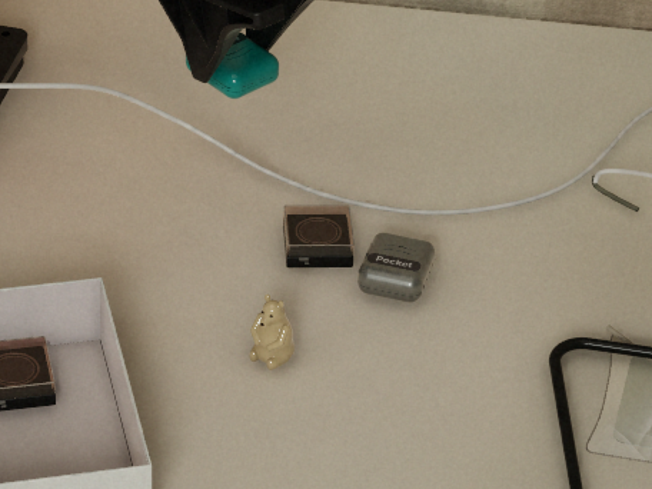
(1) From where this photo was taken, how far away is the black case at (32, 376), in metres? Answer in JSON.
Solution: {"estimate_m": 1.44}
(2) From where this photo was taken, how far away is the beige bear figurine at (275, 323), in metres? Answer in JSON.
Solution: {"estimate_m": 1.47}
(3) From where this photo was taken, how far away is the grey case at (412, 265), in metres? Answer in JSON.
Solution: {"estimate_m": 1.54}
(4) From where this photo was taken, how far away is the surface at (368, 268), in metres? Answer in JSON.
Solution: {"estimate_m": 1.53}
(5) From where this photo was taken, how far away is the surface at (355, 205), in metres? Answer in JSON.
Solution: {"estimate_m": 1.61}
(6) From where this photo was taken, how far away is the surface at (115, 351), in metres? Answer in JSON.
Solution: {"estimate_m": 1.43}
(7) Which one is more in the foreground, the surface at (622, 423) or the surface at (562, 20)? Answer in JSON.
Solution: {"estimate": "surface at (622, 423)"}
